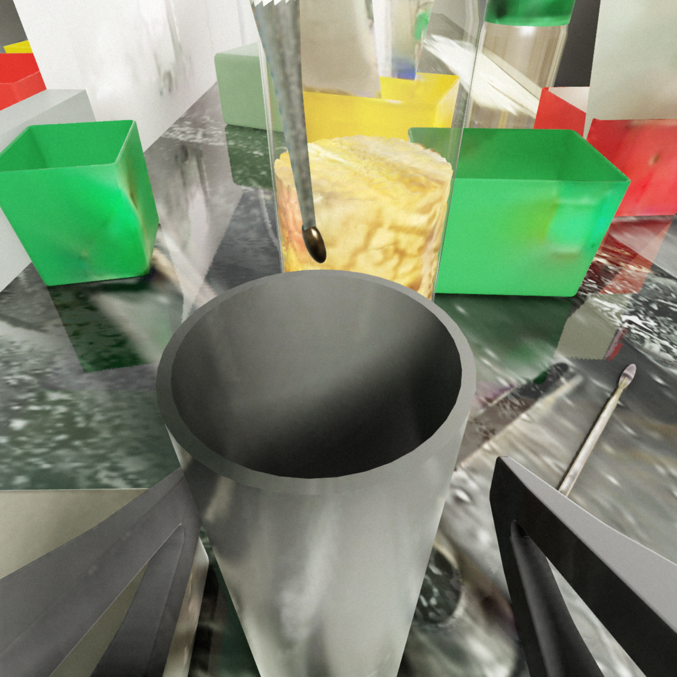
**Question:** What is the distance between the camera and the tall dark cylinder at pixel (315, 430) in mm? Digits only.
**Answer:** 113

**Question:** How far is the green bin at pixel (60, 200) to the tall dark cylinder at pixel (315, 430) in mm? Digits only.
**Answer:** 287

**Question:** Say whether the green bin at pixel (60, 200) is located less than 600 mm from the camera that shot this.
**Answer:** yes

**Question:** point (281, 455) or point (673, 56) nearer to camera
**Answer:** point (281, 455)

**Question:** distance from camera to point (116, 622) in mm? Digits only.
**Answer:** 129

**Question:** please estimate depth for point (30, 411)
(Unit: mm) Digits only.
**Answer:** 252

**Question:** Looking at this photo, is point (1, 520) farther from the camera than point (613, 445)?
**Answer:** no

